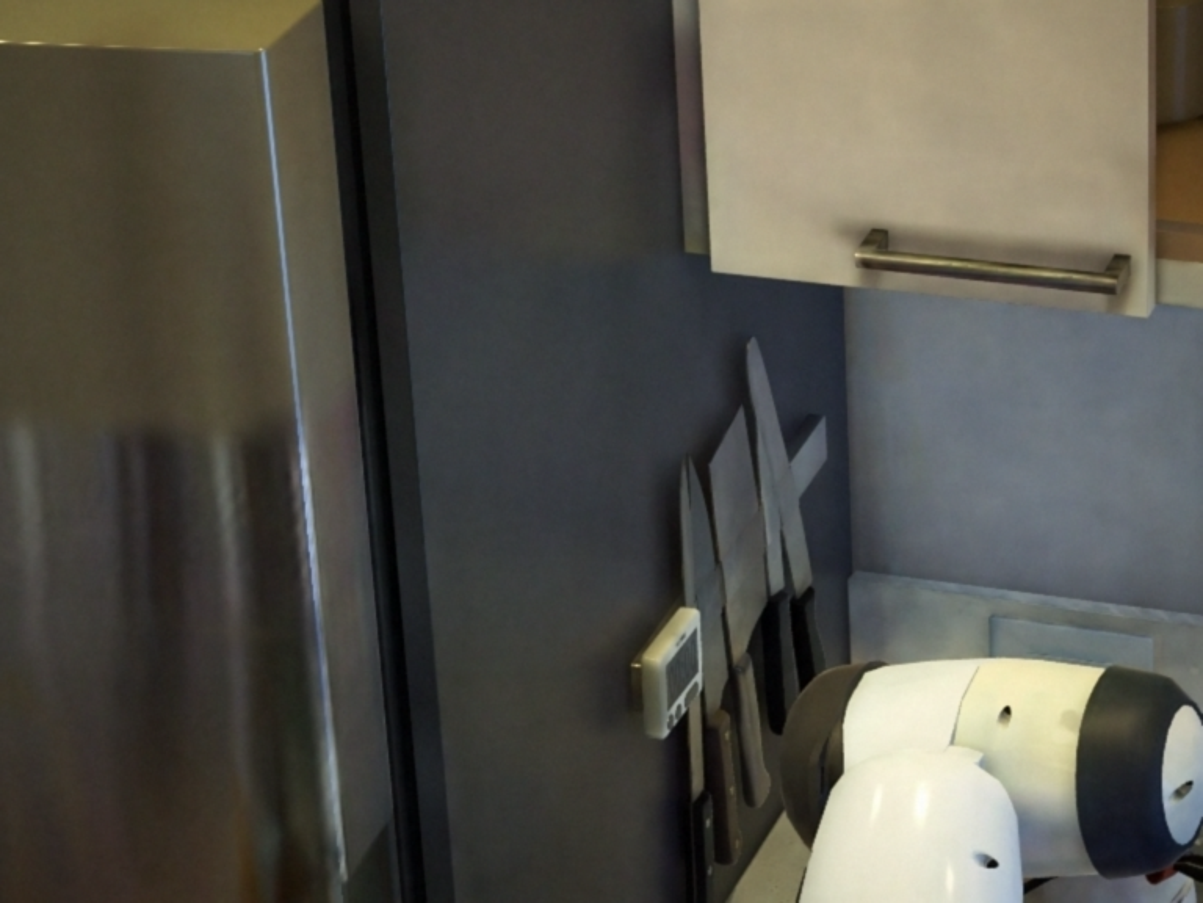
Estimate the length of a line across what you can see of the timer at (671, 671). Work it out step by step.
Physical span ≈ 7.2 cm
Endpoints: (671, 619), (671, 728)
Span in pixels = 728 - 619 = 109 px
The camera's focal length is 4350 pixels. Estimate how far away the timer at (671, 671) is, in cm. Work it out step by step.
Distance = focal length * physical span / span in pixels = 4350 * 7.2 / 109 = 287.3 cm
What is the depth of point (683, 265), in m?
2.83
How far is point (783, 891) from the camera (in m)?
3.07
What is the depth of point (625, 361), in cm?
275.0
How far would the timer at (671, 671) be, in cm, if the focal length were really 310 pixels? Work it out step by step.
Distance = focal length * physical span / span in pixels = 310 * 7.2 / 109 = 20.5 cm
